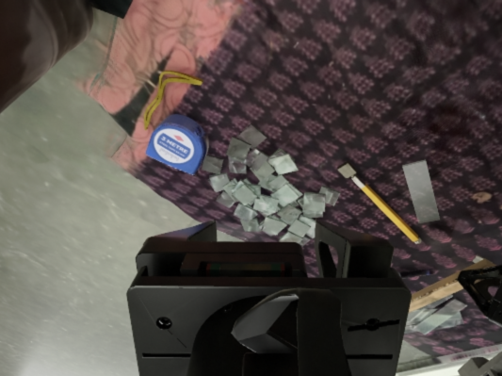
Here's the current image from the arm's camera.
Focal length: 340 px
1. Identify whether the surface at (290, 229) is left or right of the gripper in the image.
right
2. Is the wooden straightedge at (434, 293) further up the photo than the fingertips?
no
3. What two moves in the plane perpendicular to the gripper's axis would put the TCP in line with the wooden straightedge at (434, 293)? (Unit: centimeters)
right: 22.8 centimetres; down: 18.7 centimetres
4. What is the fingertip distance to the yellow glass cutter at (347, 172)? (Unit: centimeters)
24.0 centimetres
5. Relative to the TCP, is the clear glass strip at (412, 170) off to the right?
yes
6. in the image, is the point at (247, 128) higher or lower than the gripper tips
higher
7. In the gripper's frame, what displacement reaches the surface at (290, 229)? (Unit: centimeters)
right: 4.4 centimetres; down: 13.8 centimetres; forward: 25.9 centimetres
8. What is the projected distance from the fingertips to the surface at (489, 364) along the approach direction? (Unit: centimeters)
5.4 centimetres
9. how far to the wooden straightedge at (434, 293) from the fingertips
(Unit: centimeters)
34.2 centimetres
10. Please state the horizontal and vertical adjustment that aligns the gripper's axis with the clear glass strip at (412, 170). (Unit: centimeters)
right: 18.5 centimetres; down: 2.6 centimetres
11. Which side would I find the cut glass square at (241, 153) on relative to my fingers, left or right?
left
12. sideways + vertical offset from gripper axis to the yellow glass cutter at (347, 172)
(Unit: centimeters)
right: 10.8 centimetres; down: 3.3 centimetres
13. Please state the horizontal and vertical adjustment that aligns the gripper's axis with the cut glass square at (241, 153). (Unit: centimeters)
left: 2.6 centimetres; down: 1.4 centimetres
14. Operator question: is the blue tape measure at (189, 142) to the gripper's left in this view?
yes
